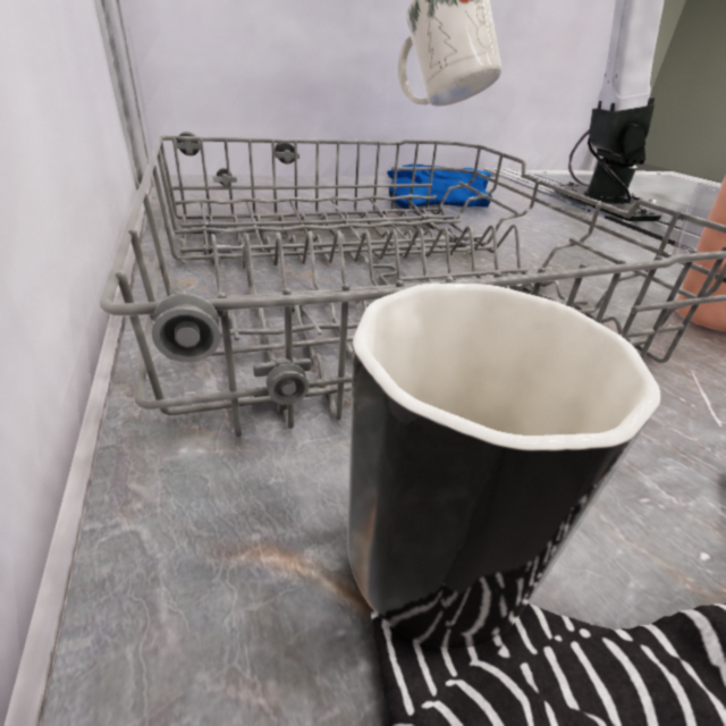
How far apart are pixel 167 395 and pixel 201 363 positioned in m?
0.038

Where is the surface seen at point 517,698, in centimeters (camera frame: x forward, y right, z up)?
(14.3, 5.1, -11.1)

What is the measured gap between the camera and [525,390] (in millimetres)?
173

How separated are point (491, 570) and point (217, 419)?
0.187m

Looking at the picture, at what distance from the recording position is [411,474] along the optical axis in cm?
11.3

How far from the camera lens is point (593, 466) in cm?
10.0

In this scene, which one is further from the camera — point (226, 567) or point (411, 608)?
point (226, 567)

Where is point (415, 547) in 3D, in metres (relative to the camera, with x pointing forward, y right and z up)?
(0.128, 0.016, -0.055)

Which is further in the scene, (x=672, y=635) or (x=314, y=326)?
(x=314, y=326)

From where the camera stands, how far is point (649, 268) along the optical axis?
26.5cm

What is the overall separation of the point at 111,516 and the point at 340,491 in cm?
10.8

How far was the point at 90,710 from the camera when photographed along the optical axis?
142mm

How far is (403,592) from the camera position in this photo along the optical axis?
0.145 meters

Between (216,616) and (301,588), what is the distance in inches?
1.34

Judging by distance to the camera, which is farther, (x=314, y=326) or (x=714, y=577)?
(x=314, y=326)

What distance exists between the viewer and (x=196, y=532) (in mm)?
198

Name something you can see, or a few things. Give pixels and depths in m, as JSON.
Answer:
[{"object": "white mug", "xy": [462, 33], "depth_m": 0.535}, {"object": "black mug", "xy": [462, 421], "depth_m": 0.097}, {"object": "grey wire dish rack", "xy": [286, 386], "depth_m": 0.211}]

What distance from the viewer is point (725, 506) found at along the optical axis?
23.3 centimetres
